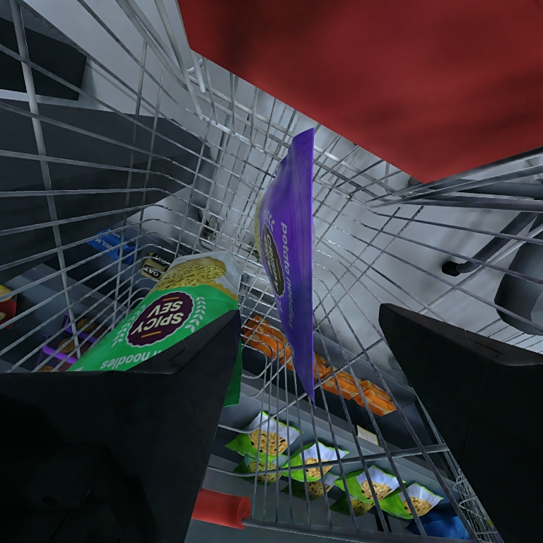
The arm brings its fingertips to the purple snack bag at (x=287, y=242) by translating the gripper 1 cm to the left, 2 cm up and 7 cm forward.
Aligning the claw with the wire shopping cart at (x=471, y=59) in the tool frame takes 9 cm to the right and 12 cm up.
Getting the TCP in line with pixel (x=378, y=68) takes 5 cm to the right and 13 cm up.
